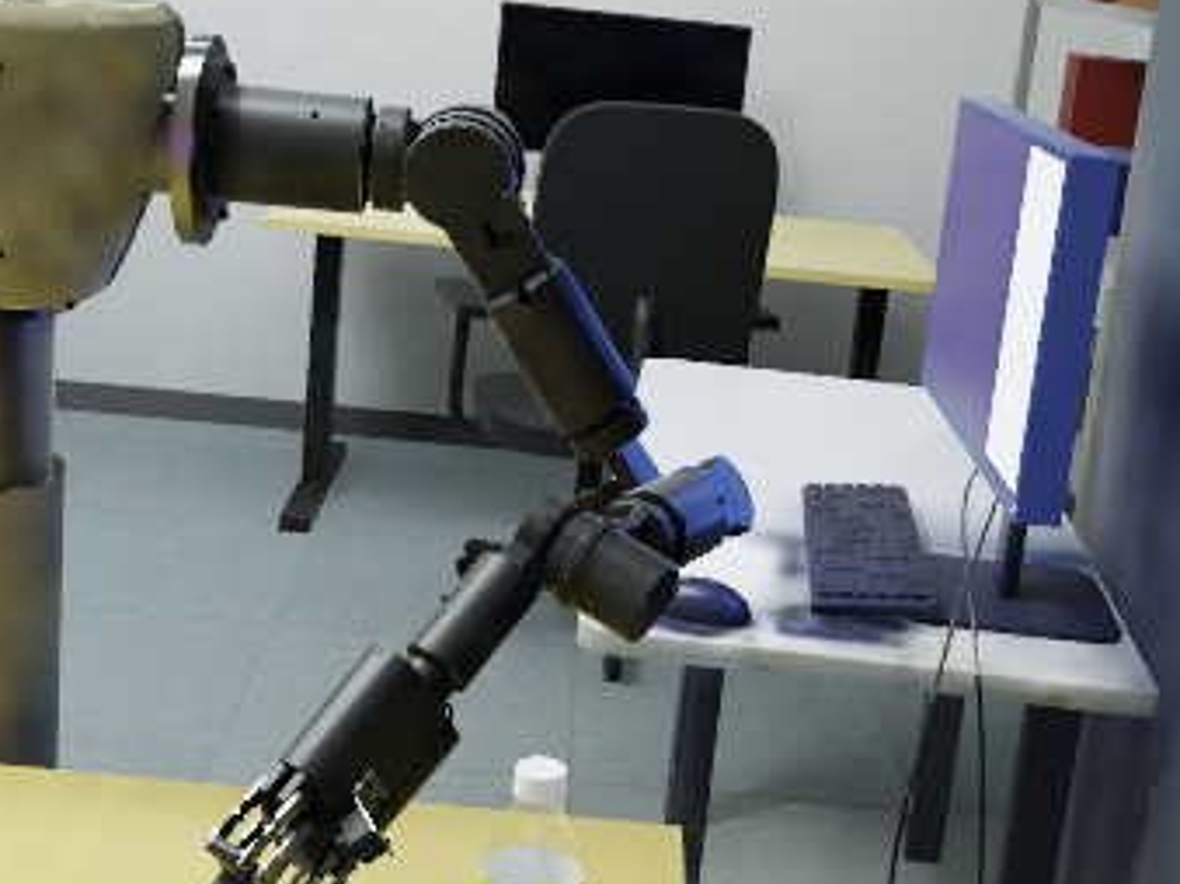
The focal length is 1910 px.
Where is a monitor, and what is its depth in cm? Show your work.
Position in the image: (1011, 283)
Opposite edges: (1018, 111), (1022, 636)
Span in pixels = √((1022 - 1018)² + (636 - 111)²) = 525 px
Real span ≈ 53.9 cm
Depth = focal length × real span / span in pixels = 1910 × 53.9 / 525 = 196.1 cm
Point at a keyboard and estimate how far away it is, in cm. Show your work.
Position in the image: (851, 527)
Opposite edges: (808, 551), (921, 551)
Span in pixels = 921 - 808 = 113 px
Real span ≈ 12.4 cm
Depth = focal length × real span / span in pixels = 1910 × 12.4 / 113 = 209.6 cm
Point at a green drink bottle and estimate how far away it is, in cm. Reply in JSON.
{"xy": [527, 878], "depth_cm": 109.1}
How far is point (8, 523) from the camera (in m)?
1.53
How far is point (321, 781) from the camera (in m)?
1.14
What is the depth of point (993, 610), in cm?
200.5
